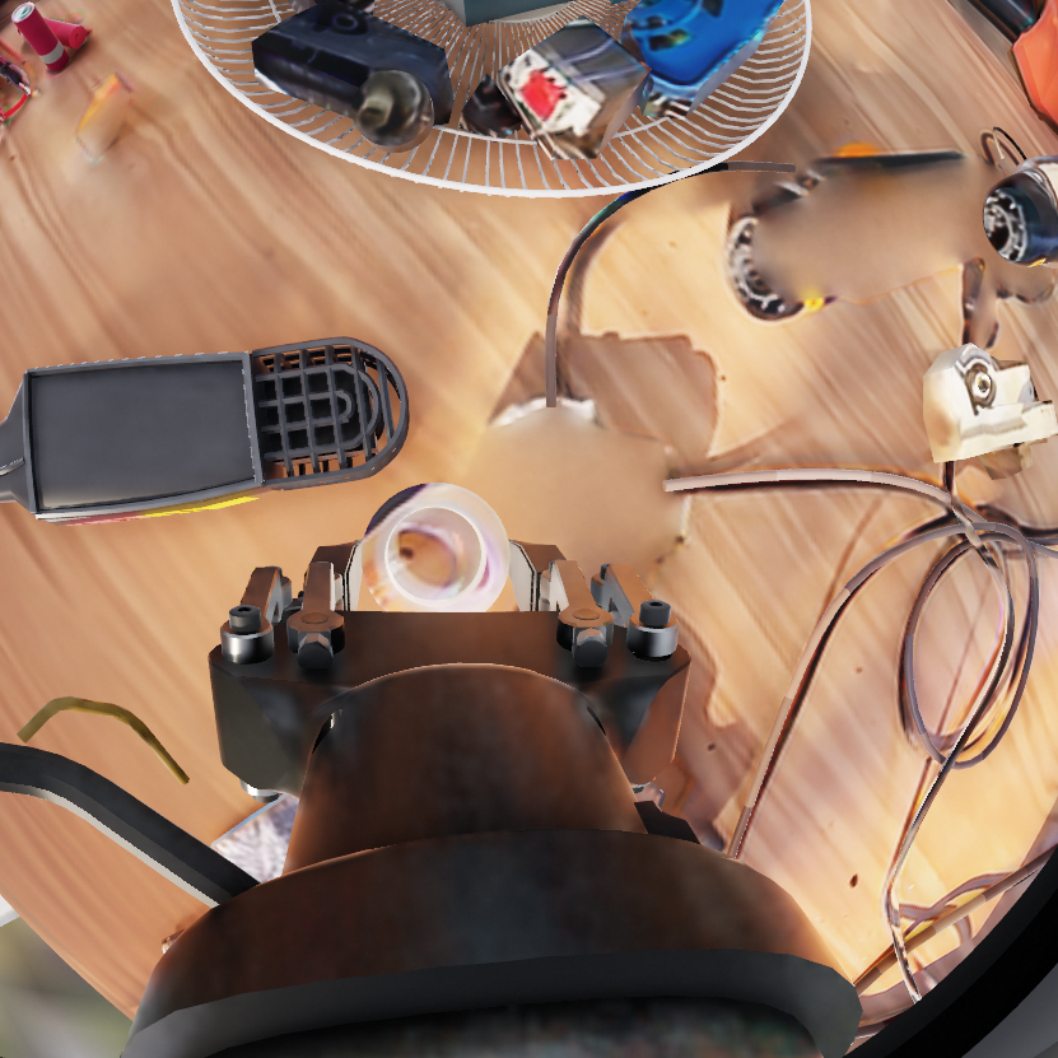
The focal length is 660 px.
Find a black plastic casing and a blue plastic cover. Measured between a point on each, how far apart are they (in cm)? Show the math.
Black plastic casing: at (74, 439), depth ≈ 23.5 cm
Blue plastic cover: at (711, 14), depth ≈ 26.9 cm
Gap in the image plane ≈ 35.4 cm
Depth gap = 26.9 − 23.5 = 3.4 cm
Distance = √(gap in the image plane² + depth gap²) = √(35.4² + 3.4²) = 35.6 cm
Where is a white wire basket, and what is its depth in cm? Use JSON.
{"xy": [278, 122], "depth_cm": 24.7}
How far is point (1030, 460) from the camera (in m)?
0.28
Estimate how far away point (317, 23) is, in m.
0.26
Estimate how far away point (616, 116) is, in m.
0.27
